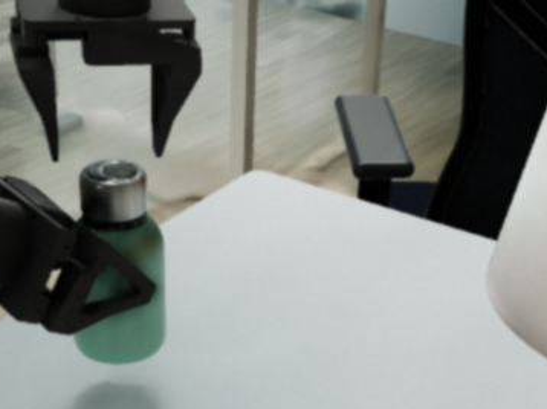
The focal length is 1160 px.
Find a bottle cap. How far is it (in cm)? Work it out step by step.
Position in the image: (124, 188)
Edges: (79, 190), (146, 190)
Apparent span = 146 - 79 = 67 px
Physical span: about 4.3 cm
Distance = focal length * physical span / apparent span = 1160 * 4.3 / 67 = 74.4 cm
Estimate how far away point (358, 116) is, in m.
1.677
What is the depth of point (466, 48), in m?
1.310
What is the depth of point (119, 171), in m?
0.769
